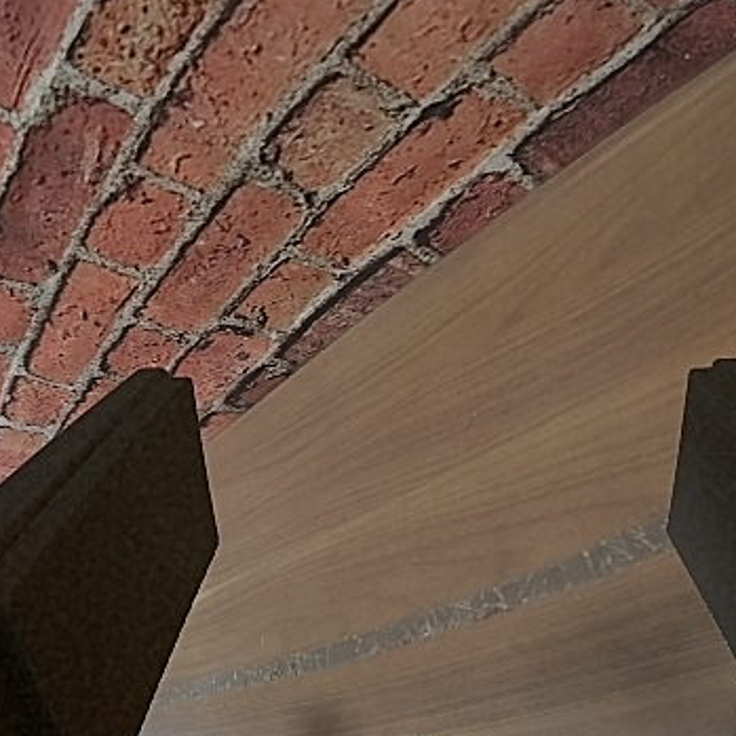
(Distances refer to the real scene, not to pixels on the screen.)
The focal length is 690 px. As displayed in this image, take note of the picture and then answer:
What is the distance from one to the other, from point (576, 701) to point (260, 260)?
376 millimetres

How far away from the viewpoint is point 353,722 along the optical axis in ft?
1.53

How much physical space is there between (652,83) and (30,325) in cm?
52.4

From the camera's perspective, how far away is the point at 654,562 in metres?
0.32

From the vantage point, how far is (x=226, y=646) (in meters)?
0.63

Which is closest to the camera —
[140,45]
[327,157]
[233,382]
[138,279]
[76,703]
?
[76,703]

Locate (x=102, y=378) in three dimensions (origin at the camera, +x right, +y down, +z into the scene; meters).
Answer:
(-0.260, 0.009, 0.639)

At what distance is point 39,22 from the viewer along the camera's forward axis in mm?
323

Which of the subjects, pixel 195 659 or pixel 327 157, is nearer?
pixel 327 157

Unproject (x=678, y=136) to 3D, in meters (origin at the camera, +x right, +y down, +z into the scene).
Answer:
(0.190, -0.147, 0.381)

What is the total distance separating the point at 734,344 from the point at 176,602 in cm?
33.1

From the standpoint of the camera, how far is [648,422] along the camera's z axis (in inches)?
13.78

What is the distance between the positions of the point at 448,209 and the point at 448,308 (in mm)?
74

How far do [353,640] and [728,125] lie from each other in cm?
44.0

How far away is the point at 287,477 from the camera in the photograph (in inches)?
24.32

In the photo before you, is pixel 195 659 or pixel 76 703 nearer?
pixel 76 703

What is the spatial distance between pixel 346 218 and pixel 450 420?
0.540 ft

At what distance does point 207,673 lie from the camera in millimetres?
650

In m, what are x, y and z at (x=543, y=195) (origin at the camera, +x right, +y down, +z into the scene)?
(0.121, -0.122, 0.461)

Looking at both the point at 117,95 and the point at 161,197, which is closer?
the point at 117,95

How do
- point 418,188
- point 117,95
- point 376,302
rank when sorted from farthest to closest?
1. point 376,302
2. point 418,188
3. point 117,95

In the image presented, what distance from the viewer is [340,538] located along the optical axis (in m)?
0.53

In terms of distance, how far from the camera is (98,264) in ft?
1.64
